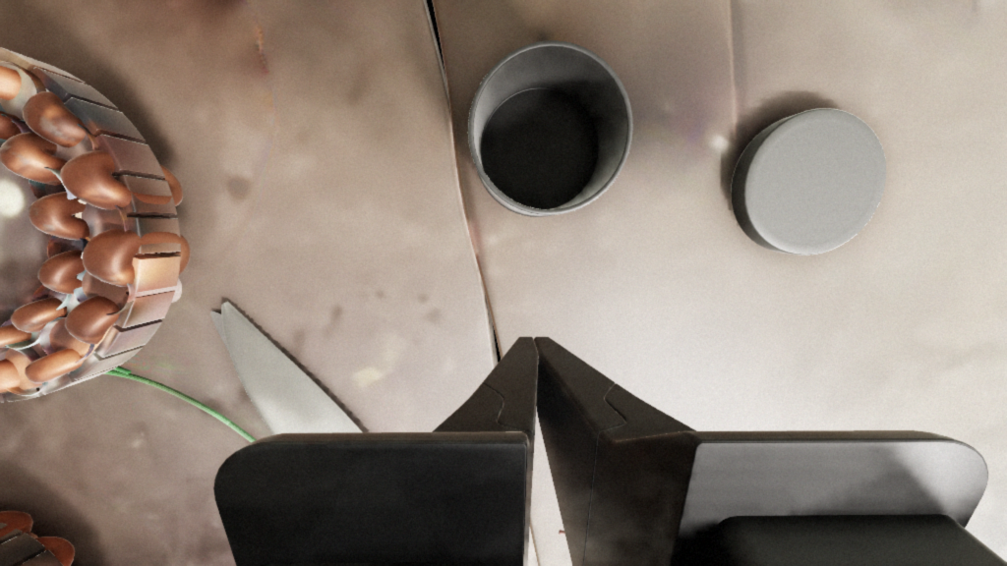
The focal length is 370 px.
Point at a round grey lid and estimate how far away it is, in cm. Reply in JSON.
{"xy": [813, 172], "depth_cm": 16.6}
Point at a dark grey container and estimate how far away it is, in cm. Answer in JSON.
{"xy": [558, 122], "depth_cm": 16.8}
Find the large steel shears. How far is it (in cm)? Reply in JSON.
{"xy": [284, 383], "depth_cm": 19.0}
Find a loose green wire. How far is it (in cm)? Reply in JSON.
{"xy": [238, 427], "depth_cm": 19.8}
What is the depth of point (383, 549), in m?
0.037
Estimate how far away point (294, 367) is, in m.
0.190
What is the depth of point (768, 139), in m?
0.163
